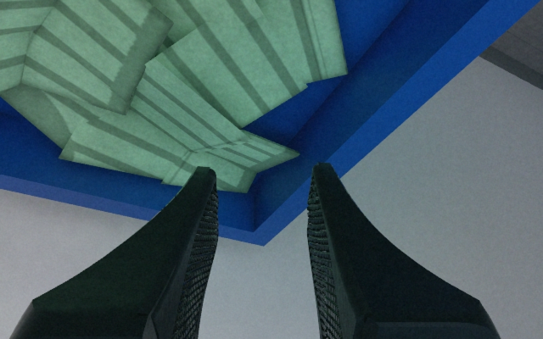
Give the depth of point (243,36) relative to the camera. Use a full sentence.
The z-distance from the camera to point (243,36) is 252 millimeters.

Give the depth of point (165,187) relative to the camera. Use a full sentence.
The z-distance from the camera to point (165,187) is 354 millimeters.

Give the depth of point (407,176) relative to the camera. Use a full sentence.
The z-distance from the camera to point (407,176) is 631 millimeters.

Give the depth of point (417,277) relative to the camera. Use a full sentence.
The z-distance from the camera to point (417,277) is 76 millimeters.

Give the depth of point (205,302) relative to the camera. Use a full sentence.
The z-distance from the camera to point (205,302) is 369 millimeters.

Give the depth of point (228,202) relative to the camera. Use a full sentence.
The z-distance from the camera to point (228,202) is 377 millimeters.

